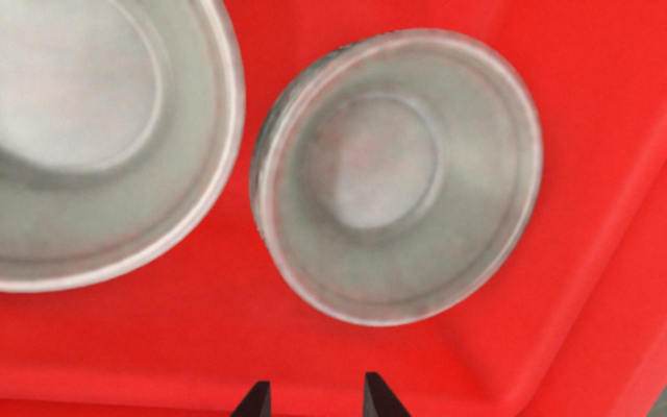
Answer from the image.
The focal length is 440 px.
<question>Farther one, the spot at <427, 387> or the small metal bowl at <390, 197>?</question>
<answer>The small metal bowl at <390, 197></answer>
<question>Taking depth into account, what's the distance between the small metal bowl at <390, 197> and the spot at <177, 253>?</question>
<answer>12.6 cm</answer>
<question>Verify: the spot at <248, 161> has smaller depth from the camera than the spot at <501, 131>.</question>
<answer>No</answer>
<question>Would the spot at <578, 15> be more than 10 cm from the camera in this shot?</question>
<answer>Yes</answer>
<question>Measure the spot at <603, 222> to the spot at <36, 299>, straight line.</question>
<answer>24.7 cm</answer>
<question>If I'm looking through this camera, how far away is the spot at <603, 222>?</question>
<answer>20.9 cm</answer>
<question>Not the pixel distance, the real one: how far is the spot at <501, 131> from the spot at <578, 15>?</question>
<answer>7.7 cm</answer>
<question>Checking: how far is the spot at <177, 253> from my camera right now?</question>
<answer>23.4 cm</answer>
